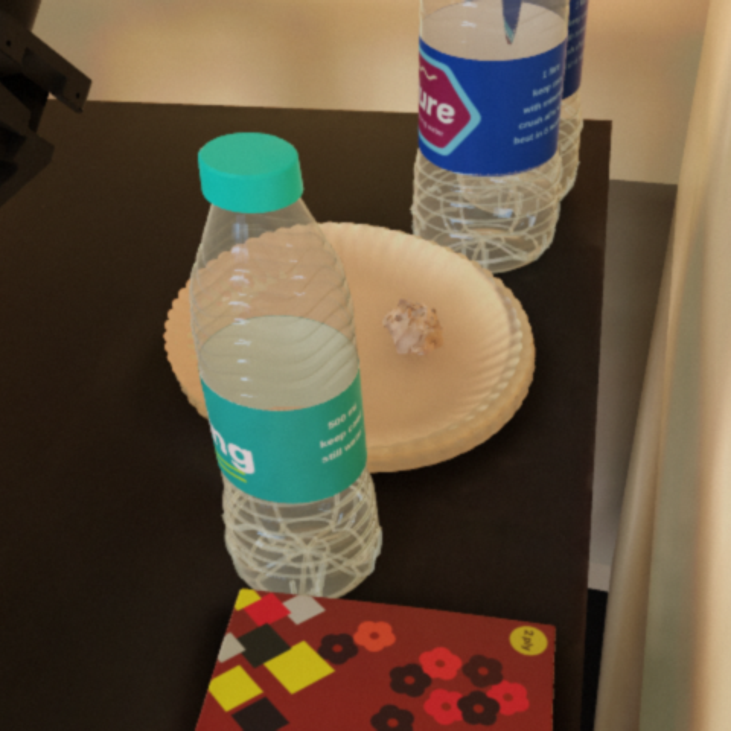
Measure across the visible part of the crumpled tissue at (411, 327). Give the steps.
Physical size ≈ 2.6 cm
Edges: (393, 337), (436, 314)
Apparent size = √((436 − 393)² + (337 − 314)²) = 49 px
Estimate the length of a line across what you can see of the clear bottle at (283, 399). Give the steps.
Physical size ≈ 6.0 cm
Edges: (207, 409), (360, 390)
Apparent size = √((360 − 207)² + (409 − 390)²) = 154 px
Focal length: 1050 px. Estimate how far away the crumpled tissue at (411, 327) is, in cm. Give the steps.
Distance = focal length × physical size ÷ apparent size = 1050 × 2.6 ÷ 49 = 55.7 cm
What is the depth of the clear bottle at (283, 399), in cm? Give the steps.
Distance = focal length × physical size ÷ apparent size = 1050 × 6.0 ÷ 154 = 40.9 cm
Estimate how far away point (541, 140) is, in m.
0.594
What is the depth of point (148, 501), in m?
0.529
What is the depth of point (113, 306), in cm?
66.1
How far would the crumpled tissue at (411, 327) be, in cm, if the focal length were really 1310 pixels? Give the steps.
Distance = focal length × physical size ÷ apparent size = 1310 × 2.6 ÷ 49 = 69.5 cm
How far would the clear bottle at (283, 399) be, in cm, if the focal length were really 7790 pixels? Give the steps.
Distance = focal length × physical size ÷ apparent size = 7790 × 6.0 ÷ 154 = 303.5 cm
